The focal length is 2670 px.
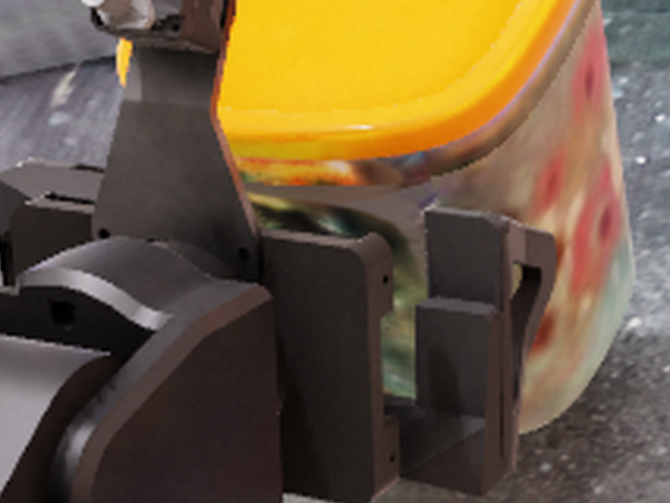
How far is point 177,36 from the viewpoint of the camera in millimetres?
612

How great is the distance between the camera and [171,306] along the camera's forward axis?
0.598 metres

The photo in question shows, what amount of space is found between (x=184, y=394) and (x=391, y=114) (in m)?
0.110

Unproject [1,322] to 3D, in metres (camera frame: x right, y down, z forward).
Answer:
(-0.077, 0.016, 0.614)

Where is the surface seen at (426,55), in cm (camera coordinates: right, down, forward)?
(2.3, -5.0, 68.8)

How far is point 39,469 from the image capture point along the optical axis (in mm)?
553

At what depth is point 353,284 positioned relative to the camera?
2.045ft

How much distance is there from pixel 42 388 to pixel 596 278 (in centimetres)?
22.9

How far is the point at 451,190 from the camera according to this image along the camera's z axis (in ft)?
2.213

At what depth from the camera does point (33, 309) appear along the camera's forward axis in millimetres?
608

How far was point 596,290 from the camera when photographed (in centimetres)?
74.5

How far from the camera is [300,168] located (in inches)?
26.44

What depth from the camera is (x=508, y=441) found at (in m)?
0.650

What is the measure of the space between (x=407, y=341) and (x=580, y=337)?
52 millimetres

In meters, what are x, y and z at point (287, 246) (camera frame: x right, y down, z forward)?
(-0.011, -0.001, 0.629)
